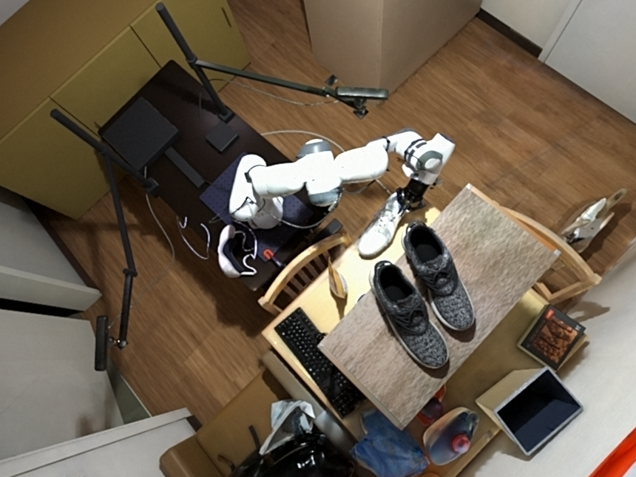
1. Assess if the shoe at (427, 341) is at a larger distance from the camera than the wooden chair at (283, 276).
no
2. What is the depth value of pixel (46, 327)? Tell me briefly.
I'd say 2.3 m.
3. How far is the open rectangular box at (521, 397) from where the picture was taken? Tell me briefly.
It's 1.7 m away.
4. In the actual world, the wooden chair at (283, 276) is how far from the grey plastic mailer bag at (282, 411)? Tell me briefly.
Best guess: 0.6 m.
5. Could you estimate how far pixel (398, 305) is from the camera? Tell me briefly.
1.1 m, roughly.
